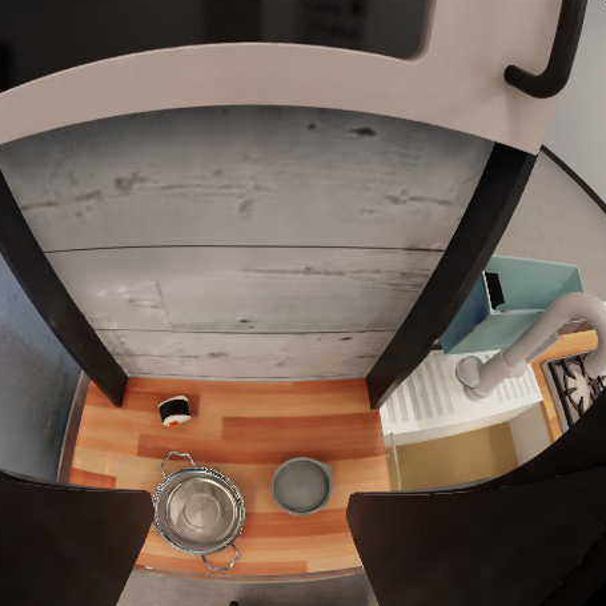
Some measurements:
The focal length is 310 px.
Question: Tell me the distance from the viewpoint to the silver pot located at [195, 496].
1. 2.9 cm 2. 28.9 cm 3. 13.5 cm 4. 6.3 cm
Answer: 2. 28.9 cm

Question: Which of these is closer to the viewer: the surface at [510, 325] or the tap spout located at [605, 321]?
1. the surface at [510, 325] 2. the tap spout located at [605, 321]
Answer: 2. the tap spout located at [605, 321]

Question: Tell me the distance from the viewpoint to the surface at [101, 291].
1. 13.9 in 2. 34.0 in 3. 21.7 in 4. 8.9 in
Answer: 4. 8.9 in

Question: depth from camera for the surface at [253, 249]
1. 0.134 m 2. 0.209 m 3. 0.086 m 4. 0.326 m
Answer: 2. 0.209 m

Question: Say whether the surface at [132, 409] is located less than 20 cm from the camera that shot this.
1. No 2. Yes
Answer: 1. No

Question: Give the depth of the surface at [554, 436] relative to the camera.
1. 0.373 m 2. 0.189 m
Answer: 1. 0.373 m

